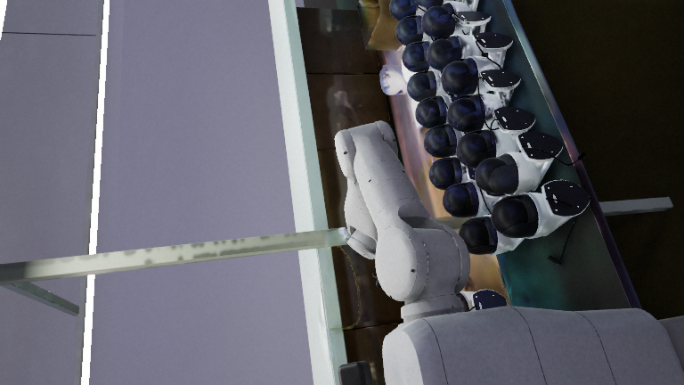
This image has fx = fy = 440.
### What's the z-distance of the crumpled white bag seen at x=389, y=75 from the camera? [m]
1.76

### Compare the depth of the spot at pixel x=435, y=27 and the spot at pixel x=547, y=262. Which is farther?
spot at pixel x=435, y=27

### Which object has the greater depth, the spot at pixel x=415, y=12 or the spot at pixel x=467, y=143?
spot at pixel x=415, y=12

